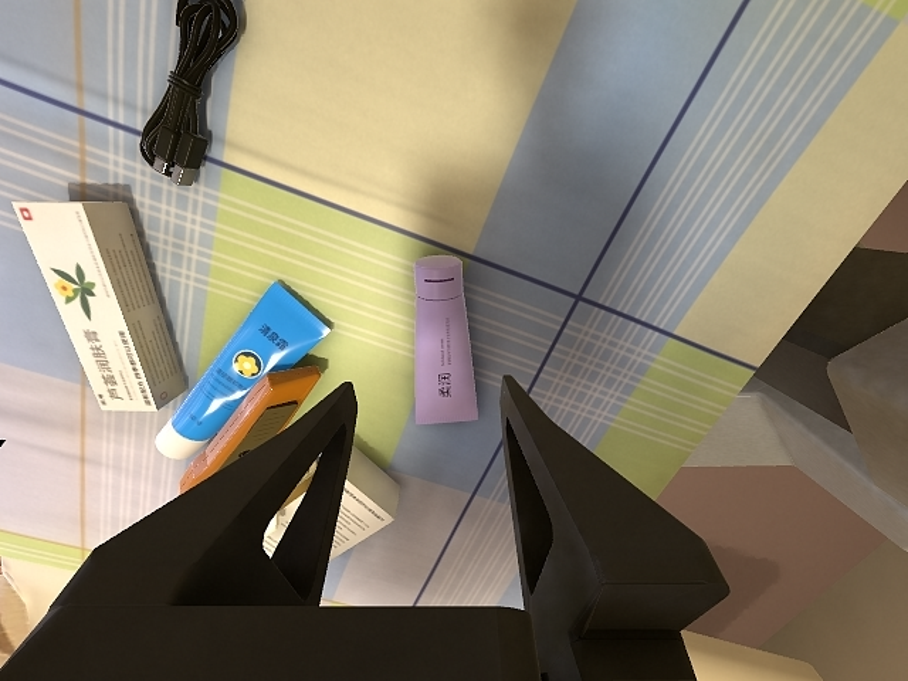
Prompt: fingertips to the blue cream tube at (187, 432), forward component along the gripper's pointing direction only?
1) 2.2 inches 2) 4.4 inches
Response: 1

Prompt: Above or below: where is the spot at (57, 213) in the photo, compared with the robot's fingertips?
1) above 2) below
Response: 1

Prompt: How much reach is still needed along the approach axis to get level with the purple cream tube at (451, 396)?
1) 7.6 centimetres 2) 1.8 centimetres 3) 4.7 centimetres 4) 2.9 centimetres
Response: 1

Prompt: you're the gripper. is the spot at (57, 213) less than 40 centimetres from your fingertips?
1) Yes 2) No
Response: 1

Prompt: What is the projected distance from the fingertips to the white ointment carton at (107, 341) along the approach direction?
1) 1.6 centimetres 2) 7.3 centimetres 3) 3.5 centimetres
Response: 2

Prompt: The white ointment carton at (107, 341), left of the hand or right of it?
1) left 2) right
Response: 1

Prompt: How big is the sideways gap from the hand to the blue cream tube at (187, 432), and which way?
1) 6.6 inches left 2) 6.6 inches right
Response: 1

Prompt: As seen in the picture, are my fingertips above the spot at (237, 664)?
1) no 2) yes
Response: 2

